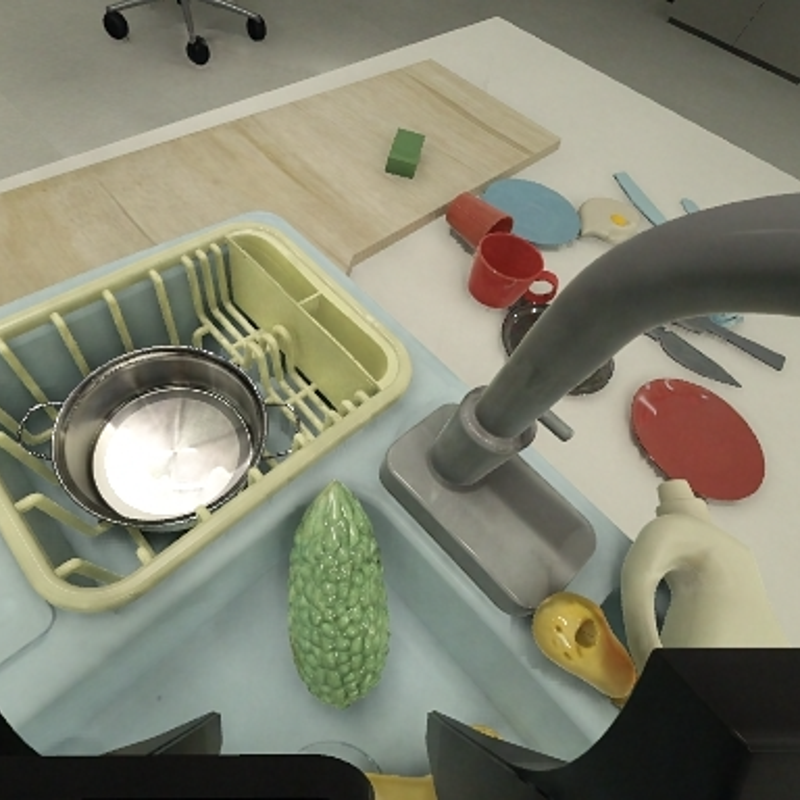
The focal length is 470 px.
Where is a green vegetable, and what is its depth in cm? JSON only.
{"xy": [338, 661], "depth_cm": 18.4}
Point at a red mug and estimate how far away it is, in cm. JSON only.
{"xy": [509, 253], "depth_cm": 41.8}
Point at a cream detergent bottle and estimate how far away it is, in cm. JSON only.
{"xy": [701, 563], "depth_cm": 18.0}
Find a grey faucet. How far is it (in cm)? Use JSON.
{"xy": [773, 271], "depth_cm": 6.5}
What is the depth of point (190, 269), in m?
0.253
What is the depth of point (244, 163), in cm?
45.3
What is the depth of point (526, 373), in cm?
12.1
